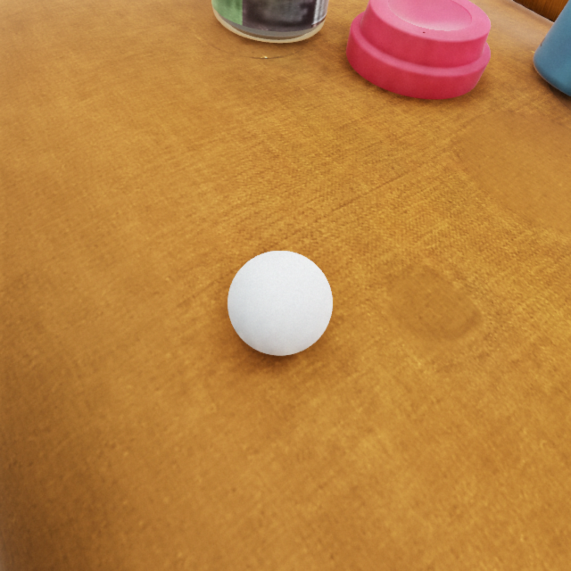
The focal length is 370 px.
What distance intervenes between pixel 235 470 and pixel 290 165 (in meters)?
0.144

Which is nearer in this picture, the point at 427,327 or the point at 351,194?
the point at 427,327

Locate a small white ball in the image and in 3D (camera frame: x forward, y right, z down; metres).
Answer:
[273,323], at (0.115, -0.004, 0.012)

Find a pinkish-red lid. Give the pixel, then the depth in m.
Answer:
(428, 58), 0.222 m

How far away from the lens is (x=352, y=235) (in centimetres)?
17.2

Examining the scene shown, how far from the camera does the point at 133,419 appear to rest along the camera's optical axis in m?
0.135

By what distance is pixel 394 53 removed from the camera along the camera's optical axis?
22.7cm

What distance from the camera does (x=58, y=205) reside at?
179mm

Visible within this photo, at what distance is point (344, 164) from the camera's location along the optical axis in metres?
0.198

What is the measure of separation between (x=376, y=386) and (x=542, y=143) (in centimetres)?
19.6

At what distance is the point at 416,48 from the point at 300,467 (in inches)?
9.24

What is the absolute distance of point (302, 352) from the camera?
0.469ft

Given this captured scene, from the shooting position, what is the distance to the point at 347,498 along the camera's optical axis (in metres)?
0.120

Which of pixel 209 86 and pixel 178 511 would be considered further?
pixel 209 86

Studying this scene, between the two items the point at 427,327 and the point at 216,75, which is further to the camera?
the point at 216,75

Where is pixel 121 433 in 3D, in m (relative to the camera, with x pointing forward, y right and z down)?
(0.133, -0.059, 0.053)

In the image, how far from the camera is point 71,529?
124 mm

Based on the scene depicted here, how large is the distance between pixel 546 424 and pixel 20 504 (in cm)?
19.2

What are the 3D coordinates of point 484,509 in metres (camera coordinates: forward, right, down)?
(0.120, 0.064, 0.072)
